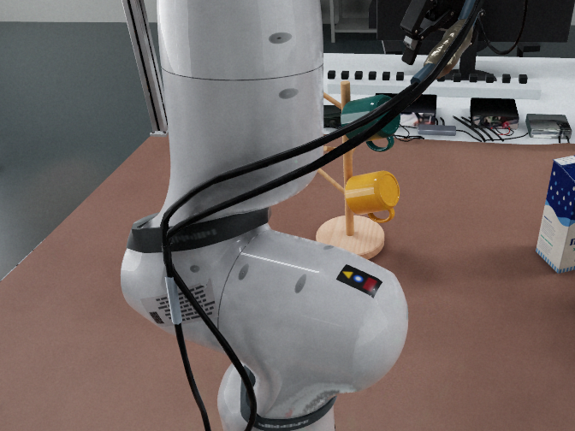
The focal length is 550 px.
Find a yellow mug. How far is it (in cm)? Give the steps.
Position in the image: (366, 197)
Opposite edges: (347, 203), (399, 193)
Size in pixels = √((399 − 347)² + (203 − 193)²) = 53 px
True size ≈ 9.5 cm
Depth = focal length × true size / size in pixels = 550 × 9.5 / 53 = 98.6 cm
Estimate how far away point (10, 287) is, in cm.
101.7
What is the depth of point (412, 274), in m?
1.000
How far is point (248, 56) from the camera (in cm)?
32.3
